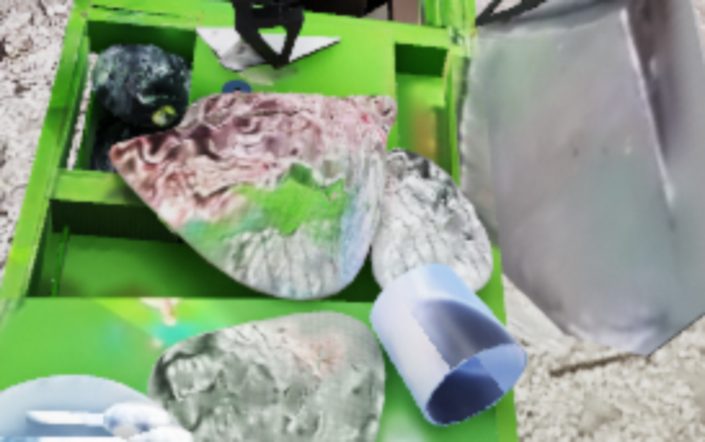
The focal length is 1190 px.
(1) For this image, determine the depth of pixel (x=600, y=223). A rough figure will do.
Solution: approximately 106 centimetres
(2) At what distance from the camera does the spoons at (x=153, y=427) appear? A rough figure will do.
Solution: approximately 90 centimetres
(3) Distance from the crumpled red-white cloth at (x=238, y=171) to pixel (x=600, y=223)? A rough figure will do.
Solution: approximately 32 centimetres
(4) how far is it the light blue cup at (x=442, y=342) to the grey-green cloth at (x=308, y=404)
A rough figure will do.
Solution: approximately 12 centimetres
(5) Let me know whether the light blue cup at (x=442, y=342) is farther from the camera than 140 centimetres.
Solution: nope
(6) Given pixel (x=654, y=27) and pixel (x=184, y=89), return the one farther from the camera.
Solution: pixel (x=184, y=89)
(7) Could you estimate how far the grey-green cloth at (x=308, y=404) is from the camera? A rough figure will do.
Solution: approximately 95 centimetres
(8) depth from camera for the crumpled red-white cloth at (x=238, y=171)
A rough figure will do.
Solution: approximately 106 centimetres
